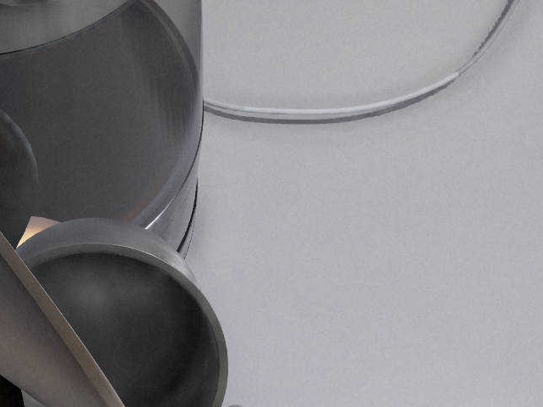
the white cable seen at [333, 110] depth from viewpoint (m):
0.511
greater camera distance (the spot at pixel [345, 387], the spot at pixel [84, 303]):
spot at pixel [345, 387]
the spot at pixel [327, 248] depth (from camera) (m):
0.489
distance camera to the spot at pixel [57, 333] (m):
0.137
